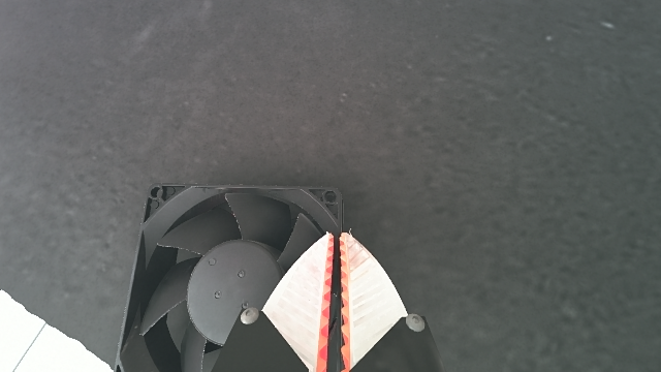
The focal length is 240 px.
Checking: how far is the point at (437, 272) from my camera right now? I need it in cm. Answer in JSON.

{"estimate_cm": 13.0}

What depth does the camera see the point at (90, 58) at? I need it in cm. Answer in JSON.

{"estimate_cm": 16.7}

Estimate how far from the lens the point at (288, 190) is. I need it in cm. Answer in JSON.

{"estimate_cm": 11.0}

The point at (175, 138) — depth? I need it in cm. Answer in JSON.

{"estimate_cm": 15.2}

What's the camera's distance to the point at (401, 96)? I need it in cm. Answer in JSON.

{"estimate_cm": 15.2}

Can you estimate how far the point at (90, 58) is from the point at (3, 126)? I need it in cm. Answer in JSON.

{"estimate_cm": 7.1}

